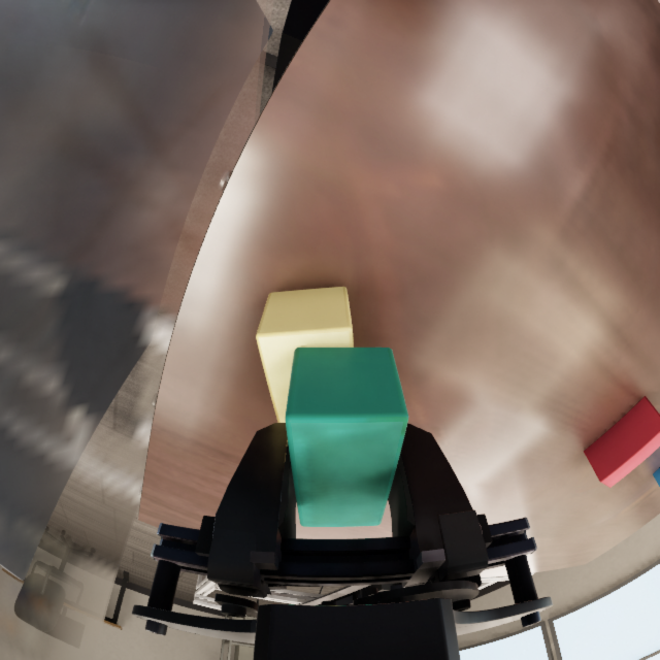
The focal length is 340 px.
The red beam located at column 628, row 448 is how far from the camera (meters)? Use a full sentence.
The red beam located at column 628, row 448 has a depth from the camera of 0.155 m.
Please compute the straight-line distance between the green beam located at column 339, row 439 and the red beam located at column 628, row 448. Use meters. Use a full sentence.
The direct distance between the green beam located at column 339, row 439 and the red beam located at column 628, row 448 works out to 0.216 m.
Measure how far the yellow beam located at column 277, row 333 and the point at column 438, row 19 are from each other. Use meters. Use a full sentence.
The direct distance between the yellow beam located at column 277, row 333 and the point at column 438, row 19 works out to 0.111 m.
